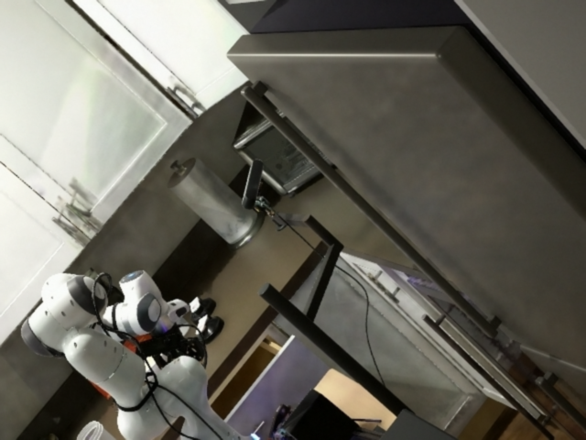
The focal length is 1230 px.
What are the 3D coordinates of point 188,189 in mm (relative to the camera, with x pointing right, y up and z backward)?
(-331, 97, -3888)

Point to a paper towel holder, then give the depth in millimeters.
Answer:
(261,220), 3998 millimeters

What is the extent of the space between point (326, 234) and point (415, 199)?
1.806ft

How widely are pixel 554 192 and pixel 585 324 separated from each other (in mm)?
536

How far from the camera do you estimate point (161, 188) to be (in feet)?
13.327

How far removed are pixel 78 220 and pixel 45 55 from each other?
48.8 centimetres

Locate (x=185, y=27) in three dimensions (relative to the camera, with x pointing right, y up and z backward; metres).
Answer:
(-0.308, 0.550, -3.531)

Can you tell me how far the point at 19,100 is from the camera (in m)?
3.518

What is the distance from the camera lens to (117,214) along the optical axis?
13.167ft

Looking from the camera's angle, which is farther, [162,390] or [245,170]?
[245,170]

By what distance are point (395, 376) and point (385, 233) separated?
1.321 m

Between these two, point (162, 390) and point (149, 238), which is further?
point (149, 238)

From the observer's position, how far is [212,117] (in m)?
4.104

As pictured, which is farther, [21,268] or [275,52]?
[21,268]

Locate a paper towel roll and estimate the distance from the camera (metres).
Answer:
[216,212], 3.933 metres

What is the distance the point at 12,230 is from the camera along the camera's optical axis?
3555 mm

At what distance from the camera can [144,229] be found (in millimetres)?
4055

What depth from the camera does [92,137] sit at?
361.6 centimetres

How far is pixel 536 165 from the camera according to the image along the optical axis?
5.778 feet
